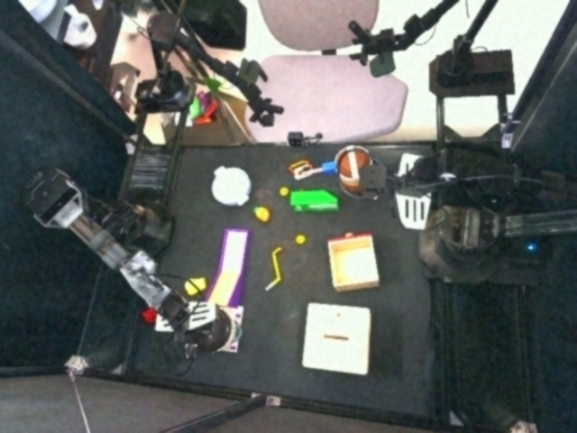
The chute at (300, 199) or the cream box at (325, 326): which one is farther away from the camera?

the chute

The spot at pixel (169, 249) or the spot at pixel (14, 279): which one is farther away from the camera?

the spot at pixel (169, 249)

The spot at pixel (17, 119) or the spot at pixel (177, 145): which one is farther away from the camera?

the spot at pixel (177, 145)

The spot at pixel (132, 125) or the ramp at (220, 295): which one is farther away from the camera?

the spot at pixel (132, 125)

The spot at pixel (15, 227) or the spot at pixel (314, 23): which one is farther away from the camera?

the spot at pixel (314, 23)

